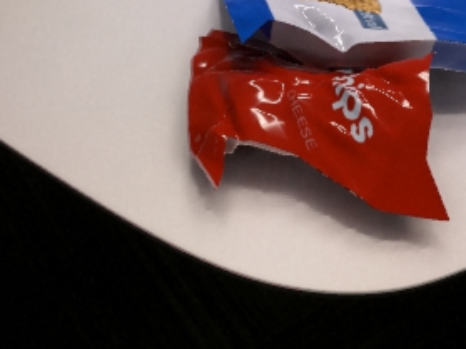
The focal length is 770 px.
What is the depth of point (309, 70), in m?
0.41
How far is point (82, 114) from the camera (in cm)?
43.8
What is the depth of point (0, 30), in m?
0.48
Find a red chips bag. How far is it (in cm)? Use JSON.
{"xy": [304, 104], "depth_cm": 39.4}
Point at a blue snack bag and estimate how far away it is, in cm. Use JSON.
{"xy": [368, 22], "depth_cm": 42.0}
